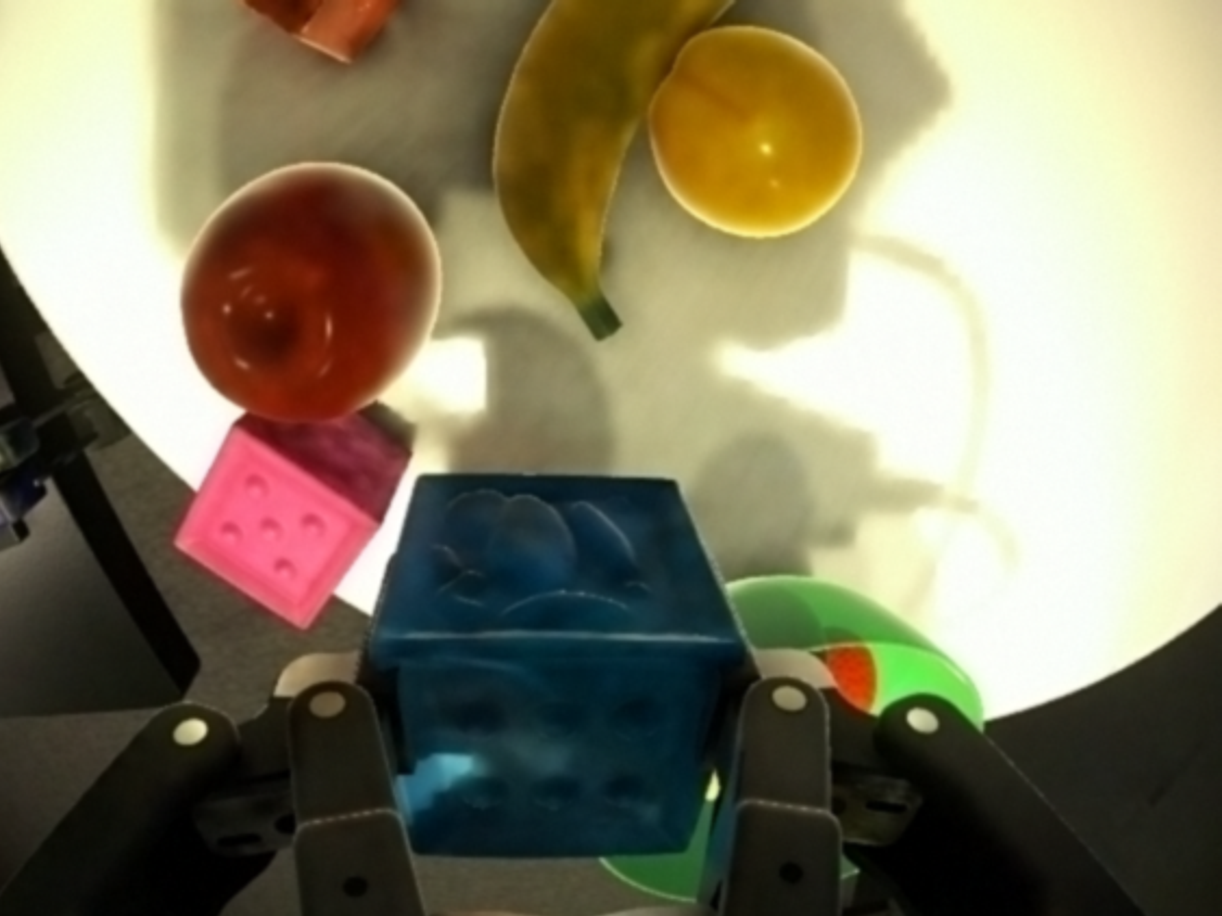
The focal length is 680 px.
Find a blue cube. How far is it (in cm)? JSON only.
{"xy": [569, 728], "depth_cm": 10.0}
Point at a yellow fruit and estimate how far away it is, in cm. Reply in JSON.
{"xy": [795, 124], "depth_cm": 13.6}
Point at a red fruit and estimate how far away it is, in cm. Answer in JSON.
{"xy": [324, 246], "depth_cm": 14.3}
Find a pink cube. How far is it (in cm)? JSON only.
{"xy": [246, 530], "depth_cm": 20.3}
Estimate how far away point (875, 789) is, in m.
0.078
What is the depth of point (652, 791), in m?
0.112
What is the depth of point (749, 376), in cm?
22.5
